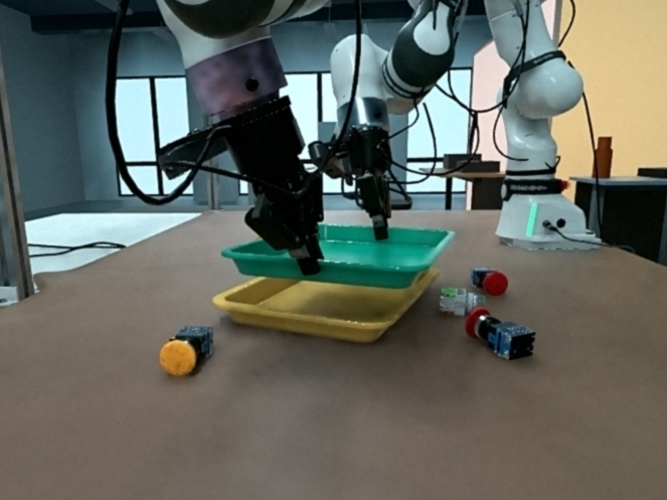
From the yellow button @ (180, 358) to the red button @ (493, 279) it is 52 cm.
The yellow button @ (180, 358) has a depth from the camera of 53 cm.
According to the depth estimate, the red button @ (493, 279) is 83 cm from the camera.
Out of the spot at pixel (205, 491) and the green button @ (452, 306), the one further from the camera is the green button @ (452, 306).
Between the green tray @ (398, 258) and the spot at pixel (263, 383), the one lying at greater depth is the green tray @ (398, 258).
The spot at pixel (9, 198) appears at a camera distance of 78 cm.
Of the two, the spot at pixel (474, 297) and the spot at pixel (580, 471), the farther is the spot at pixel (474, 297).
